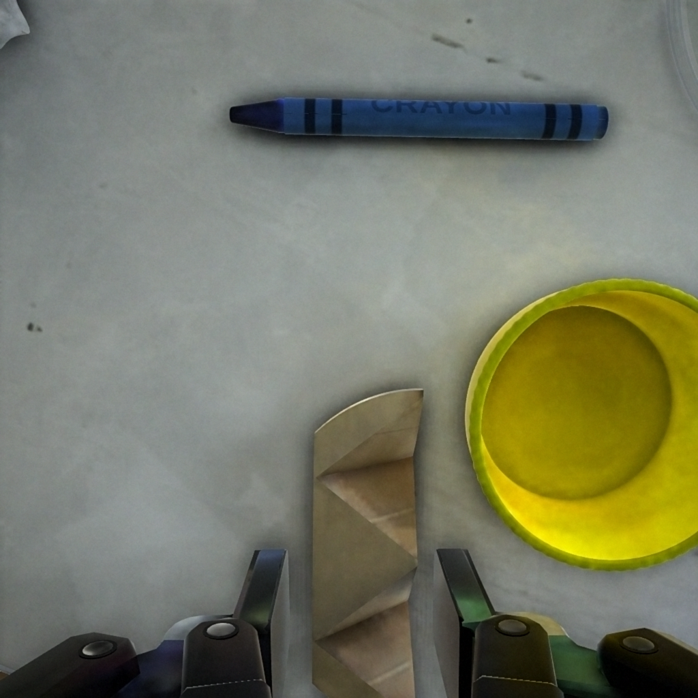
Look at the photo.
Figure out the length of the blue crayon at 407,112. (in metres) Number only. 0.085
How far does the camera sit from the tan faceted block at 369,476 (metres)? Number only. 0.162
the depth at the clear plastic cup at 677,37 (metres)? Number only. 0.165
